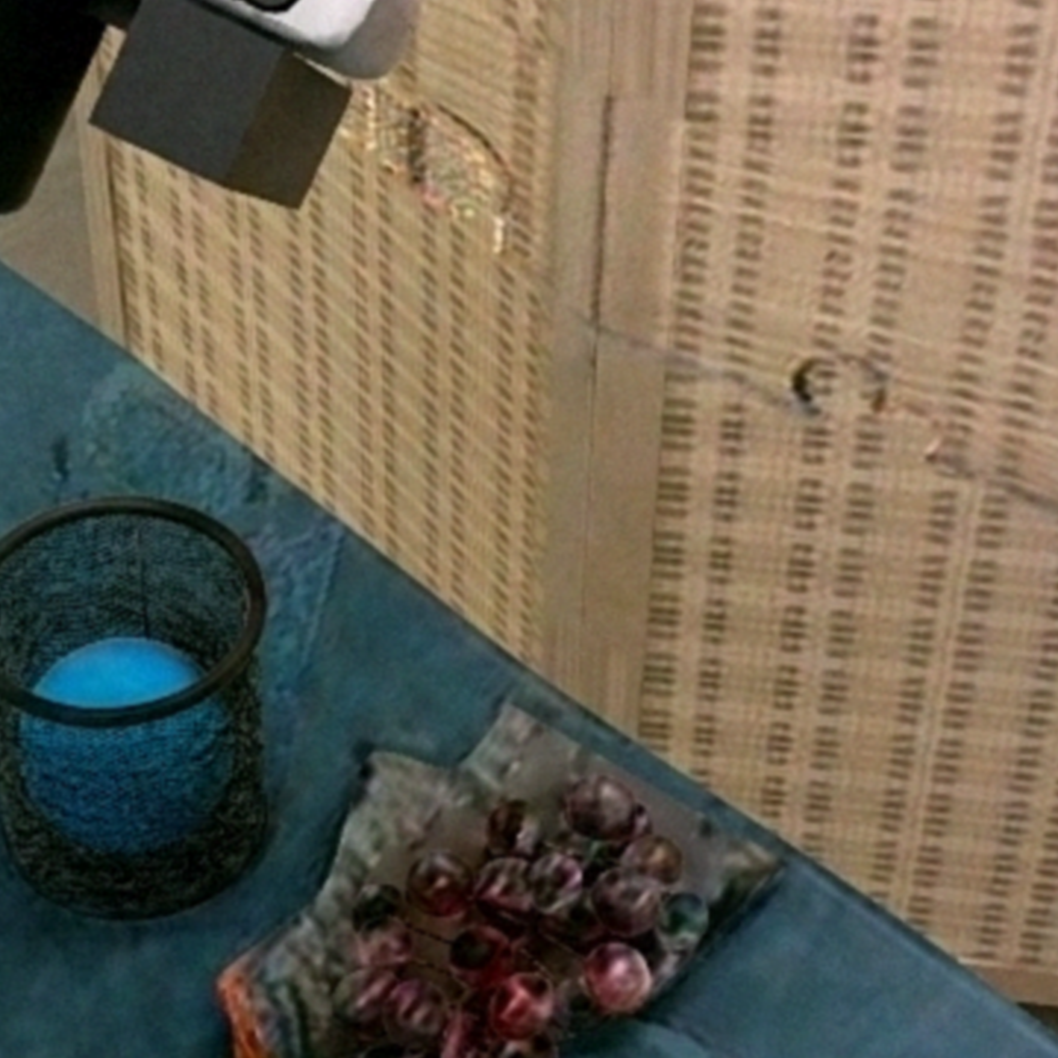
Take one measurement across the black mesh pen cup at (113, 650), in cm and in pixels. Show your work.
Actual size: about 12.6 cm
Endpoints: (113, 497), (113, 919)
Size in the image = 919 - 497 = 422 px
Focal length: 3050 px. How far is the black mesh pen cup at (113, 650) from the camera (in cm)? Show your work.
Distance = focal length * actual size / size in the image = 3050 * 12.6 / 422 = 91.1 cm
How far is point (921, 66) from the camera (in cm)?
127.2
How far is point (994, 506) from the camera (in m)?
1.455
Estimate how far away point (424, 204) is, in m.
1.508
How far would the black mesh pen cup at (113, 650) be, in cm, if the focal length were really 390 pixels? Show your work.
Distance = focal length * actual size / size in the image = 390 * 12.6 / 422 = 11.6 cm
